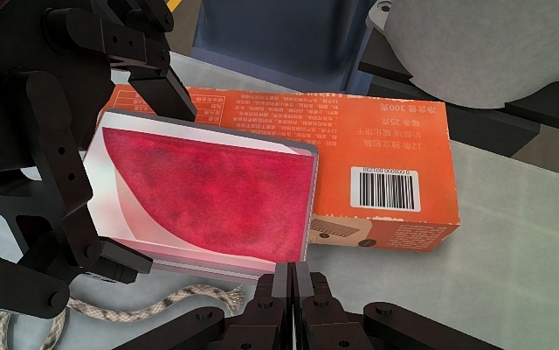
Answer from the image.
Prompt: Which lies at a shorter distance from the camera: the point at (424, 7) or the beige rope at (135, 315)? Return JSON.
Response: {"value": "beige rope at (135, 315)"}

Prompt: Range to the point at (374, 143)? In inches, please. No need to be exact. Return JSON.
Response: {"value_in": 8}

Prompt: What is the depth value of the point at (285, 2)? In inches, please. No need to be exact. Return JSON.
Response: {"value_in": 16}

